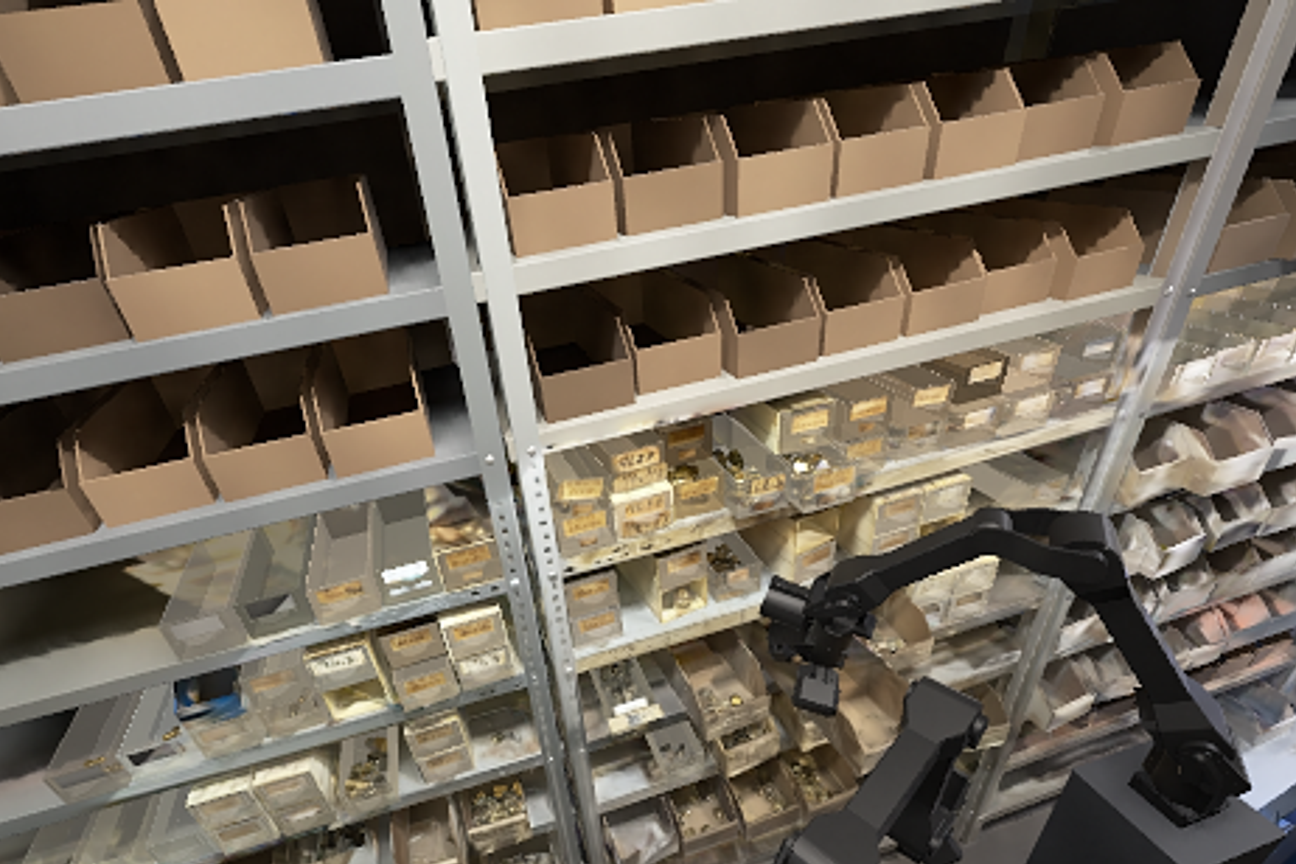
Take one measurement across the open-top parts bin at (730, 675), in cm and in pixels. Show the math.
Physical size ≈ 15.9 cm
Edges: (678, 697), (759, 663)
Size in pixels = √((759 − 678)² + (697 − 663)²) = 88 px
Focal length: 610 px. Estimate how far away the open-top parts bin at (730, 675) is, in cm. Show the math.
Depth = focal length × physical size / size in pixels = 610 × 15.9 / 88 = 110.2 cm
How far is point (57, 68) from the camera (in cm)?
52.7
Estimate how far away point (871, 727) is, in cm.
106.2
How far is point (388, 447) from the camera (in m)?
0.758
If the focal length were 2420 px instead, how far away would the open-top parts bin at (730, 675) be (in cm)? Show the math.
Depth = focal length × physical size / size in pixels = 2420 × 15.9 / 88 = 437.2 cm
